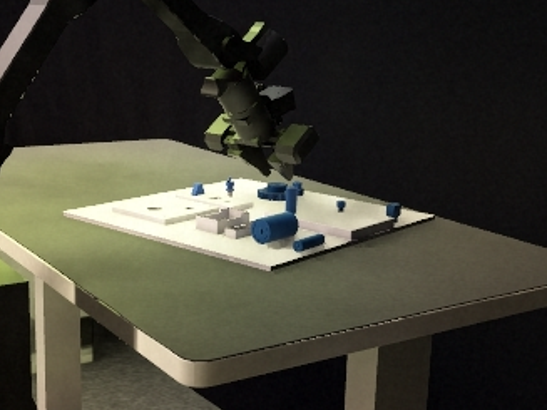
<question>Now find how far the large blue cylinder at (271, 226) is from the white task board at (186, 218). Report lengths in inches.</question>
<answer>6.6 inches</answer>
<question>Give me the depth of the large blue cylinder at (271, 226). Report lengths in inches.</question>
<answer>43.7 inches</answer>
<question>I'd like to know the distance between pixel (522, 292) and pixel (367, 236). Report lengths in inches.</question>
<answer>9.7 inches</answer>
<question>What's the distance to the white task board at (186, 218) from the camera position (inches)?</question>
<answer>48.3 inches</answer>
<question>Which one is closer to the lens, pixel (315, 261) or pixel (278, 144), in this image?</question>
<answer>Pixel (315, 261)</answer>
<question>Of pixel (367, 236) and pixel (522, 292), which sits deeper in the scene?</question>
<answer>Pixel (367, 236)</answer>
